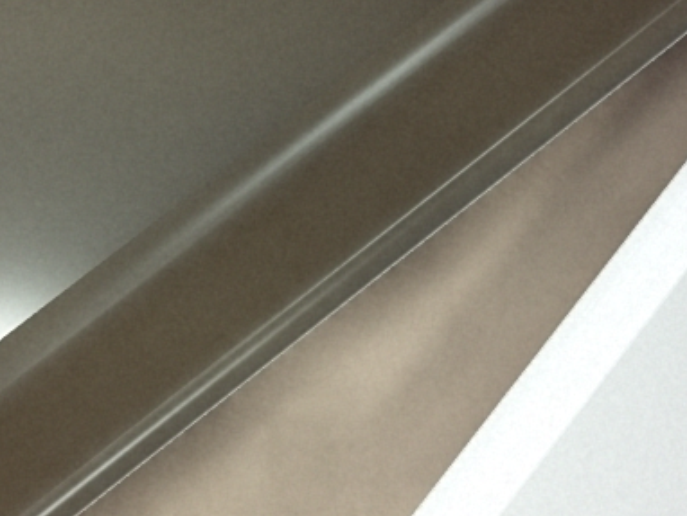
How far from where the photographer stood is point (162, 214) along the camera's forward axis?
23.7 cm

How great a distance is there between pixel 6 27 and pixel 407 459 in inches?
3.74

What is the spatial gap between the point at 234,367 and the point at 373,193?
35 mm

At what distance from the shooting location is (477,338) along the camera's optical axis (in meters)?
0.249

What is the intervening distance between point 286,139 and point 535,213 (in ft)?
0.145

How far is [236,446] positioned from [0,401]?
39mm

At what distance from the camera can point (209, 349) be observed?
0.694 ft

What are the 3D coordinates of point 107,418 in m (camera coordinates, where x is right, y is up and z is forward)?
(-0.034, -0.023, 0.210)

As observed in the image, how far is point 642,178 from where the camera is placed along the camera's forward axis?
0.841ft

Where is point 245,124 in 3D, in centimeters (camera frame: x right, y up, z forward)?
(-1.6, 2.1, 24.0)

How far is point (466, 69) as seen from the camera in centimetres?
23.9

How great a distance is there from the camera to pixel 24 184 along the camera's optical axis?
0.233 metres

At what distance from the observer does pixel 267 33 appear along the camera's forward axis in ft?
0.795

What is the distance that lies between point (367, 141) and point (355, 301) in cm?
2.7

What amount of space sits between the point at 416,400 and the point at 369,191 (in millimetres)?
40

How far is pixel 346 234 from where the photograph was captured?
0.218 metres

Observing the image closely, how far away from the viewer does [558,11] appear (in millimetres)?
239

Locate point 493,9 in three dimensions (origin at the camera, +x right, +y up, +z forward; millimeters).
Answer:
(25, 41, 248)
